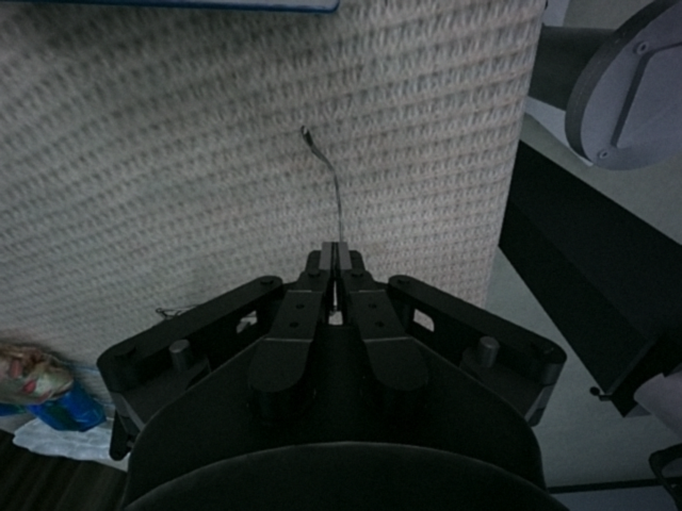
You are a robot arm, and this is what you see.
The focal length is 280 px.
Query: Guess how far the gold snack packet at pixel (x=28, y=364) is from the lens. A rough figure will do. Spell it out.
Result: twenty-eight centimetres
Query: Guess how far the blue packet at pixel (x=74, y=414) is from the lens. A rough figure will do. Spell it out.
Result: thirty-five centimetres
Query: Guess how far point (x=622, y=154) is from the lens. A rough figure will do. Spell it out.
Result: forty centimetres
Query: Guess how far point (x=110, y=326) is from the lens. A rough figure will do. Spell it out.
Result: twenty-seven centimetres
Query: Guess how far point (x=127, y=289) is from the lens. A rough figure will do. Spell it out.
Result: twenty-four centimetres
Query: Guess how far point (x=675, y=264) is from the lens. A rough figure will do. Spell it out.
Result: thirty-eight centimetres
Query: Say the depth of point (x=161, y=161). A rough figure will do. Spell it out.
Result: seventeen centimetres
